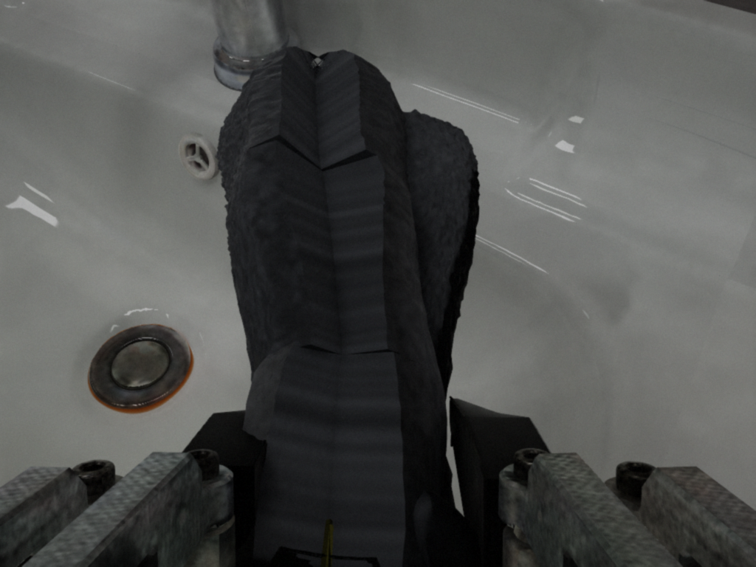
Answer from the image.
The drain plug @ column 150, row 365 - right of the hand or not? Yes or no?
no
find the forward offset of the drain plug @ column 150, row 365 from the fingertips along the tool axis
Looking down the gripper's axis, the fingertips are behind the drain plug @ column 150, row 365 by 25.4 cm.
